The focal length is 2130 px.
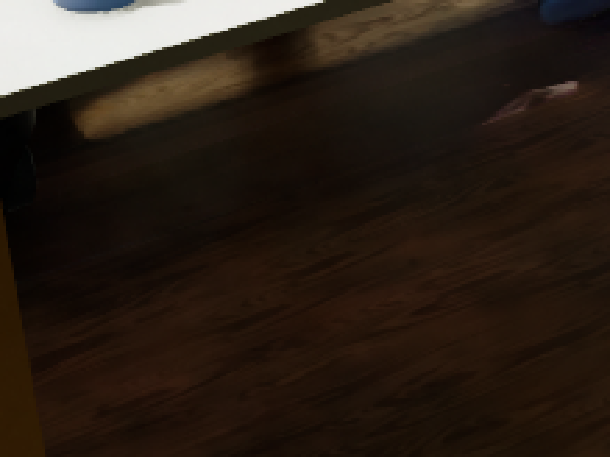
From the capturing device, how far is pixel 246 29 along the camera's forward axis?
2027mm

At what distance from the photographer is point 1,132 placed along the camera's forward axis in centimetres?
334.6

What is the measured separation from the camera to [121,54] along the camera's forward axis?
1988 mm

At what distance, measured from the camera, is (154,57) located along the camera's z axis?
6.537 ft

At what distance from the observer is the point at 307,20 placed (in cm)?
205.7

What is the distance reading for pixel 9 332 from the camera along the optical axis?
87.63 inches

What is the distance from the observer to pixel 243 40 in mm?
2031

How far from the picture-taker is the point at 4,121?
334.7cm

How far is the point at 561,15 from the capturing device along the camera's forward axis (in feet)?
13.083
